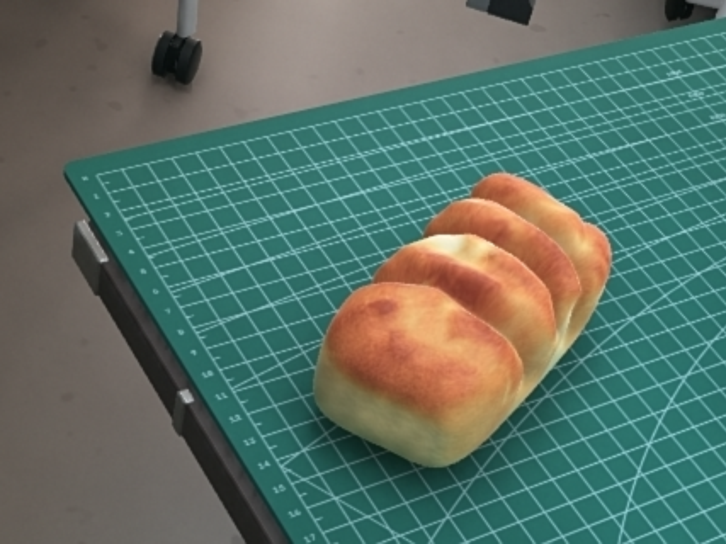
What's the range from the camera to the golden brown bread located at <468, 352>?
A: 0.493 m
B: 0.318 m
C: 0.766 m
A

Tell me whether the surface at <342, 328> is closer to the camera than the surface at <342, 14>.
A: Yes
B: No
A

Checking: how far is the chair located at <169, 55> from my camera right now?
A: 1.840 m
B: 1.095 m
A

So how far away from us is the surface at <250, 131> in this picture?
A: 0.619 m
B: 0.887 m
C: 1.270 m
A

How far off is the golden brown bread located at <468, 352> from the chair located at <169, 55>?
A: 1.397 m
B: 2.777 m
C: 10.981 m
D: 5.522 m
A

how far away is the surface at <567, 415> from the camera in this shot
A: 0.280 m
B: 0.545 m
B

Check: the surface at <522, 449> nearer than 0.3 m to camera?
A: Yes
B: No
B

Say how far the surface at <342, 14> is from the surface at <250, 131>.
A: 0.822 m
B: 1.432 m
B

